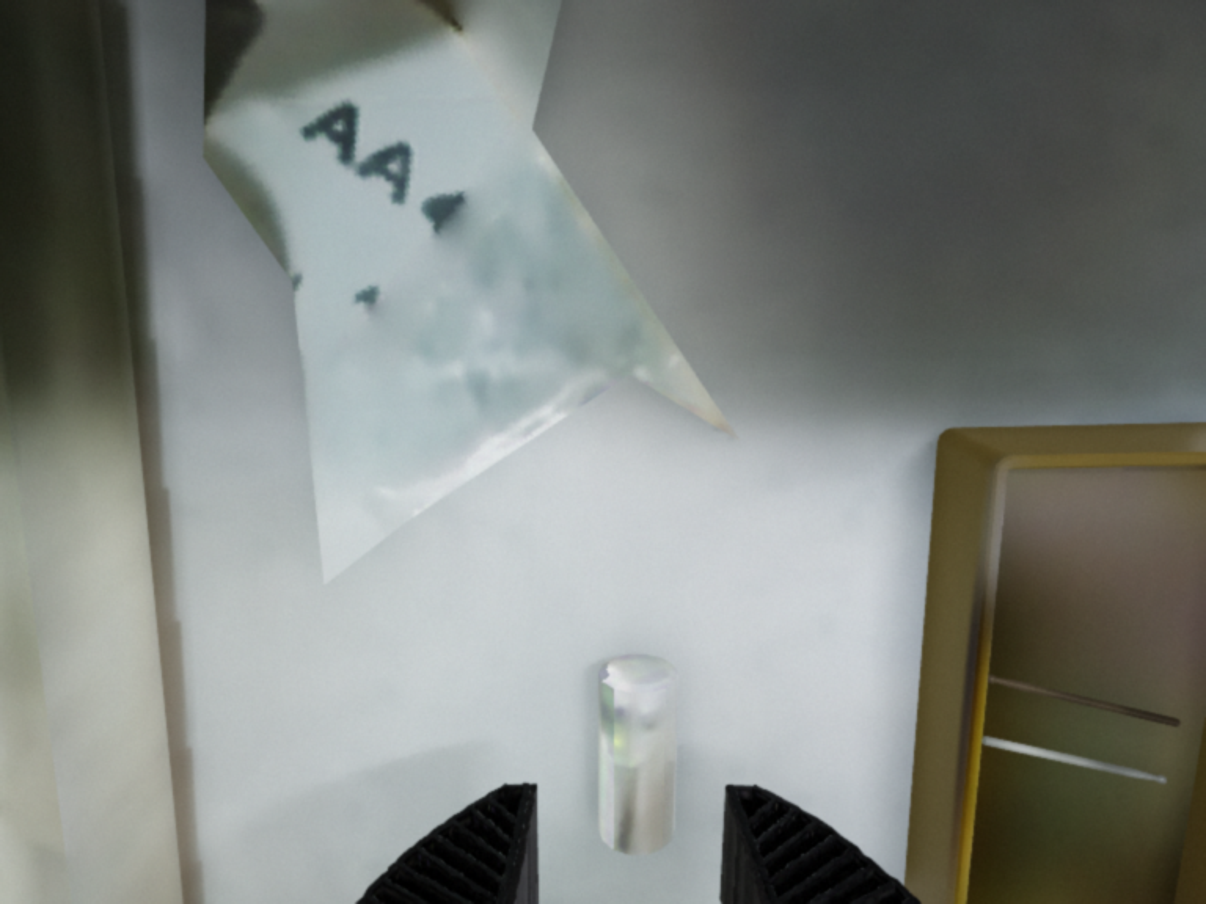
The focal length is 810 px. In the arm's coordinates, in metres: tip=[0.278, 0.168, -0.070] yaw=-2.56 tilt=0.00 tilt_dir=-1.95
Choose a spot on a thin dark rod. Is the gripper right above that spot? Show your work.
Thin dark rod: pixel (1114, 705)
Spot straight below the gripper: (627, 784)
Error right in the picture ≈ 0.105 m
Error up in the picture ≈ 0.014 m
Picture right, in the arm's axes = (cos(yaw), sin(yaw)) = (cos(-2.56), sin(-2.56)) = (-0.836, -0.549)
Picture up, in the arm's axes = (-sin(yaw), cos(yaw)) = (0.549, -0.836)
Move = error right × picture right + error up × picture up = 0.105 × (-0.836, -0.549) + 0.014 × (0.549, -0.836) = (-0.080, -0.069) m
New position = tip + move = (0.278, 0.168) + (-0.080, -0.069) = (0.198, 0.099) m
Length of the move = √((-0.080)² + (-0.069)²) = 0.106 m
Lined up (within 0.02 m)? 0.106 ≥ 0.02, so no
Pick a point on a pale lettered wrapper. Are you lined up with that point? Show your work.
Pale lettered wrapper: pixel (396, 277)
Spot straight below the gripper: (627, 784)
Error right in the picture ≈ -0.047 m
Error up in the picture ≈ 0.104 m
Picture right, in the arm's axes = (cos(yaw), sin(yaw)) = (cos(-2.56), sin(-2.56)) = (-0.836, -0.549)
Picture up, in the arm's axes = (-sin(yaw), cos(yaw)) = (0.549, -0.836)
Move = error right × picture right + error up × picture up = -0.047 × (-0.836, -0.549) + 0.104 × (0.549, -0.836) = (0.096, -0.061) m
New position = tip + move = (0.278, 0.168) + (0.096, -0.061) = (0.374, 0.107) m
Length of the move = √(0.096² + (-0.061)²) = 0.114 m
Lined up (within 0.02 m)? 0.114 ≥ 0.02, so no
